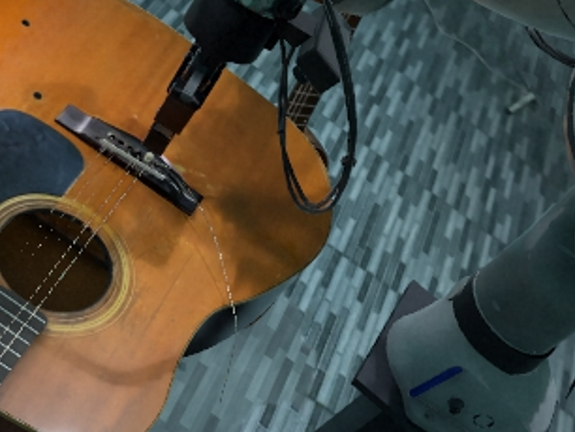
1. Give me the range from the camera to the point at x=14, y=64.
85.0 centimeters
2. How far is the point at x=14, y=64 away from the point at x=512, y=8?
55.1 centimeters
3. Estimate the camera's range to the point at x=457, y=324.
97.0 centimeters
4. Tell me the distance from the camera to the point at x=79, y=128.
84.2 centimeters
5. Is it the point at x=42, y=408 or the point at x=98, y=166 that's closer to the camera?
The point at x=42, y=408
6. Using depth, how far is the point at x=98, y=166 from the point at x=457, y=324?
41.7 centimeters
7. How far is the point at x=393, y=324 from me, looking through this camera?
107.3 centimeters
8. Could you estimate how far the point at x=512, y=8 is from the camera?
44.7 centimeters
